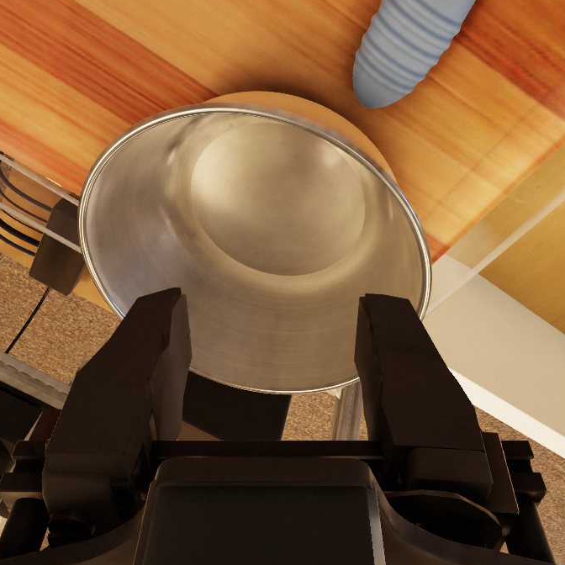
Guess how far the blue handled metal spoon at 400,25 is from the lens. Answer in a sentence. The depth of the blue handled metal spoon at 400,25 is 15.9 cm.
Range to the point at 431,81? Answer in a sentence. Measured from the camera, the point at 431,81 is 17.9 cm away.
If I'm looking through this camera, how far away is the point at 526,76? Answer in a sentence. The picture puts the point at 526,76 at a depth of 17.2 cm.
